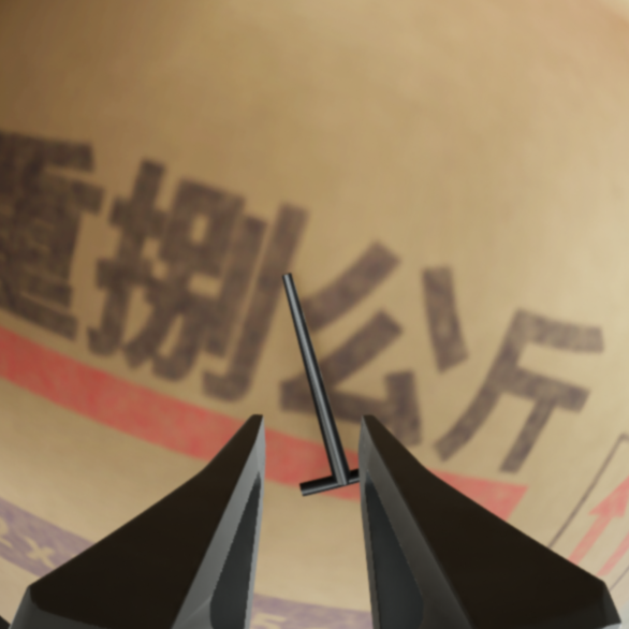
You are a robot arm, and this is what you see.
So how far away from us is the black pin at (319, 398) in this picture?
About 0.123 metres from the camera.
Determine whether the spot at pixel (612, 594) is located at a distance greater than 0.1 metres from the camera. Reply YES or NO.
YES.
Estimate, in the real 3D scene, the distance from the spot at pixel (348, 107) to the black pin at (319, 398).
Just about 0.083 metres.
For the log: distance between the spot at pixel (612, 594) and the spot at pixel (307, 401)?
0.240 metres
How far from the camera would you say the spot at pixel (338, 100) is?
0.105 metres or so.
